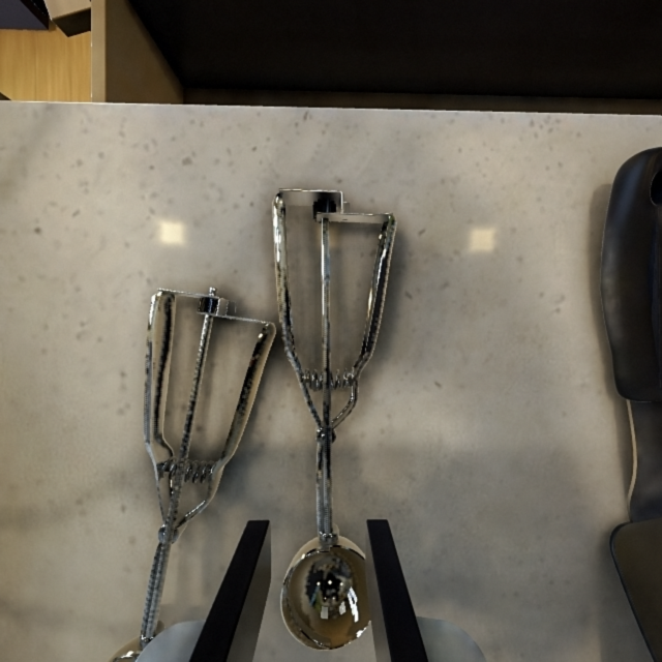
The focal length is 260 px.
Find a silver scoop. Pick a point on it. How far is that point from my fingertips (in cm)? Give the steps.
Where the fingertips would meet: at (318, 545), depth ~ 8.5 cm
Silver scoop: at (325, 592), depth ~ 12.6 cm
Forward = object depth - fingertip depth = 12.6 - 8.5 = 4.1 cm
Right of the fingertips ~ 0.1 cm
Down from the fingertips ~ 5.8 cm
Distance = sqrt(forward**2 + right**2 + down**2) = sqrt(4.1**2 + 0.1**2 + 5.8**2) = 7.1 cm
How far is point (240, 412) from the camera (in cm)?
12.4
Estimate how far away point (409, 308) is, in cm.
14.0
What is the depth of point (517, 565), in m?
0.145
